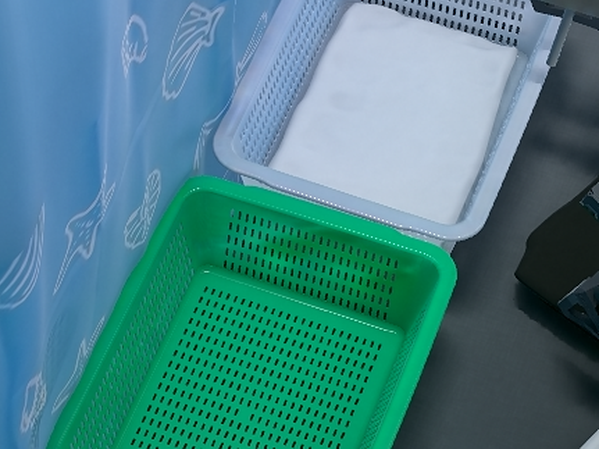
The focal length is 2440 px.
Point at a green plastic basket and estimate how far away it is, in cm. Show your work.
Position in the image: (416, 281)
Edge pixels: (118, 299), (406, 410)
Apparent span = √((406 − 118)² + (410 − 299)²) = 309 px
True span ≈ 27.4 cm
Depth = focal length × true span / apparent span = 2440 × 27.4 / 309 = 216.4 cm
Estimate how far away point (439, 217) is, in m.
2.311
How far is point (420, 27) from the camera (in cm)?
245.2
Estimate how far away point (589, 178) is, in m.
2.368
